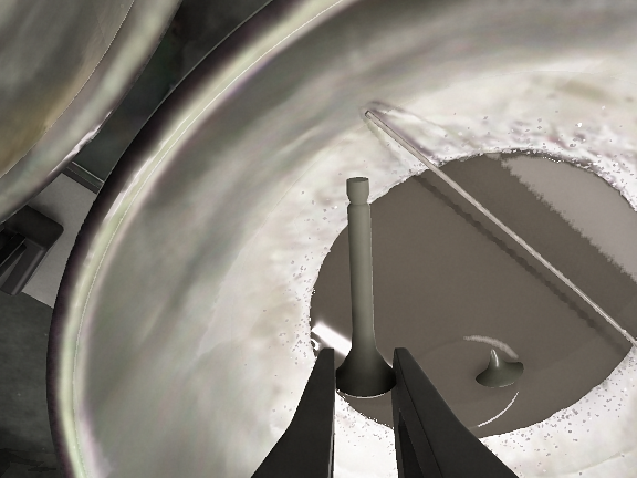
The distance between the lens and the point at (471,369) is 10 inches.
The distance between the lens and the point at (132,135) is 9 inches.
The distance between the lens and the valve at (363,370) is 5 inches.
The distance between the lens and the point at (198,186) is 6 inches.
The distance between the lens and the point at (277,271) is 9 inches.
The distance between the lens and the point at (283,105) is 6 inches.
